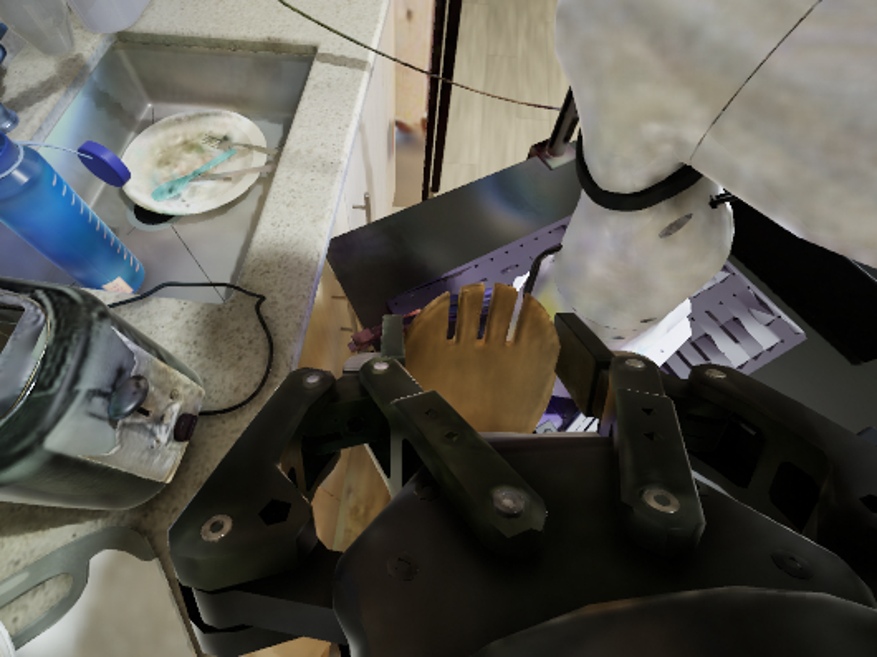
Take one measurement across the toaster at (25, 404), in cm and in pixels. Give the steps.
Real size ≈ 15.1 cm
Edge pixels: (14, 502), (39, 281)
Size in the image = √((39 − 14)² + (502 − 281)²) = 222 px
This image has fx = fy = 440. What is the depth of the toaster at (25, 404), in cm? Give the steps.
Distance from the camera = focal length × real size / size in the image = 440 × 15.1 / 222 = 29.9 cm
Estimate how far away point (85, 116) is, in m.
0.774
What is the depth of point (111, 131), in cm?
84.0
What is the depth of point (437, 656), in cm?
5.7
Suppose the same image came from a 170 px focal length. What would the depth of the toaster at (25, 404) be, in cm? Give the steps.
Distance from the camera = focal length × real size / size in the image = 170 × 15.1 / 222 = 11.6 cm
